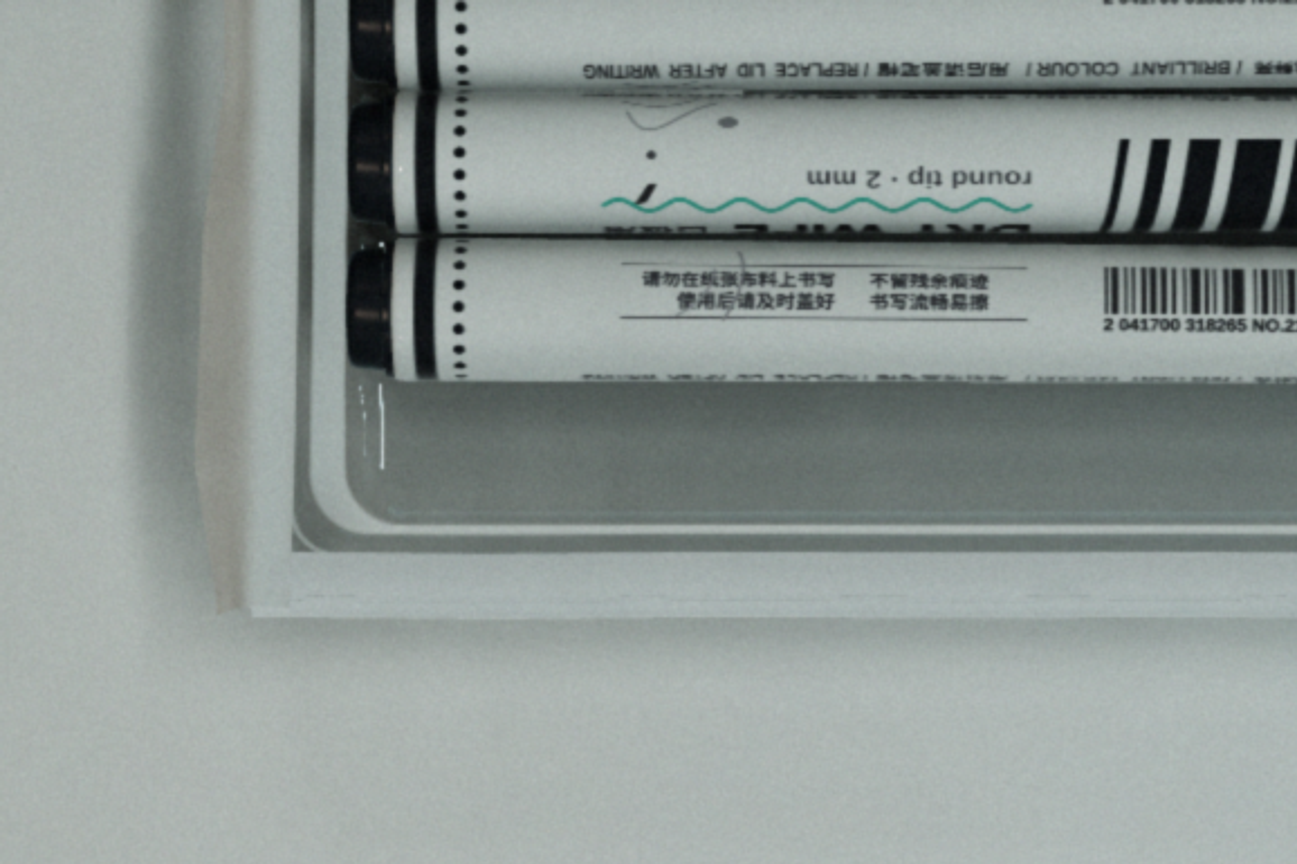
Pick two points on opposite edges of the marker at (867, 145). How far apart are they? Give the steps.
True size ~ 1.5 cm
Edge pixels: (867, 94), (867, 232)
Size in the image = 232 - 94 = 138 px
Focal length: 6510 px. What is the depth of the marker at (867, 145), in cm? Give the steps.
Distance = focal length * true size / size in the image = 6510 * 1.5 / 138 = 70.8 cm
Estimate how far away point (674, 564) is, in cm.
68.0
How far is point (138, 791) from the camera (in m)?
0.711
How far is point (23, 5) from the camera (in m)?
0.719
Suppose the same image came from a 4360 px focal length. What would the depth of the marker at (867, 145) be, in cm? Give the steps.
Distance = focal length * true size / size in the image = 4360 * 1.5 / 138 = 47.4 cm
